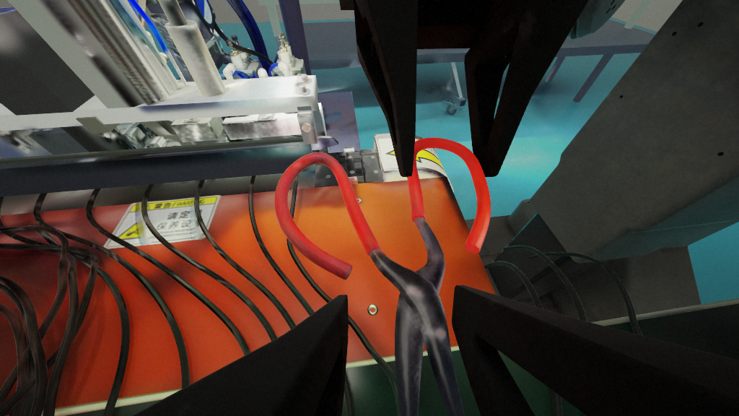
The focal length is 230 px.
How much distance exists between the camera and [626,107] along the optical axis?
335 mm

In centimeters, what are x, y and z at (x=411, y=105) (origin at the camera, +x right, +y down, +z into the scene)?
(1.6, -3.9, 8.8)

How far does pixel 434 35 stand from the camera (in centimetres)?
12.1

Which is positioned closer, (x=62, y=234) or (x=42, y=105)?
(x=42, y=105)

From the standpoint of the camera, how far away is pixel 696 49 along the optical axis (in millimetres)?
264

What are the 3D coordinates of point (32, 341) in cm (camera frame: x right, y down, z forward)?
(-18.6, 7.3, 12.6)

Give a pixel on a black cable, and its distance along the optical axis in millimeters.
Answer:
(130, 269), 170 millimeters

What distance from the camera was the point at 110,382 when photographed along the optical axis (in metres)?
0.132

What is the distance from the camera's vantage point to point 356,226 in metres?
0.091

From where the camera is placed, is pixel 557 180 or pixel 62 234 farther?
pixel 557 180

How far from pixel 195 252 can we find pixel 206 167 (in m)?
0.076

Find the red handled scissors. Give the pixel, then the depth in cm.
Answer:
(425, 286), 7.7 cm

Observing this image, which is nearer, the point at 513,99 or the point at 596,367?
the point at 596,367

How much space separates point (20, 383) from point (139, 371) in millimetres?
55

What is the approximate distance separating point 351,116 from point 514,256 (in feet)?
1.869

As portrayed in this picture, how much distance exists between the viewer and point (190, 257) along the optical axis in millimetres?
182

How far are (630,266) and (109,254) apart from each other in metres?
0.894

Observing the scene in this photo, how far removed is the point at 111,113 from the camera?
0.171 m

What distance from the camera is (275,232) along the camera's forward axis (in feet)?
0.643
